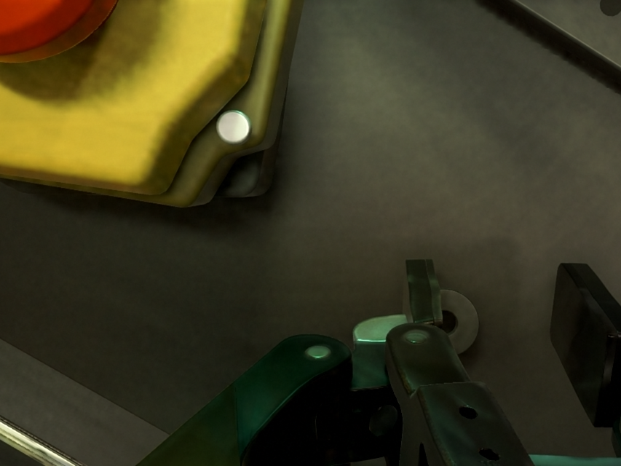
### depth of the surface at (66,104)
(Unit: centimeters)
13.3 cm

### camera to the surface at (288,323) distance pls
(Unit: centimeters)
19.5 cm

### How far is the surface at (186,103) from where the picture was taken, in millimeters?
132 mm

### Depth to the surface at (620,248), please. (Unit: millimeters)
187 mm

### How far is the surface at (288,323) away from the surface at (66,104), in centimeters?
8.9 cm

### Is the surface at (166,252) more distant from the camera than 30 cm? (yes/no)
no

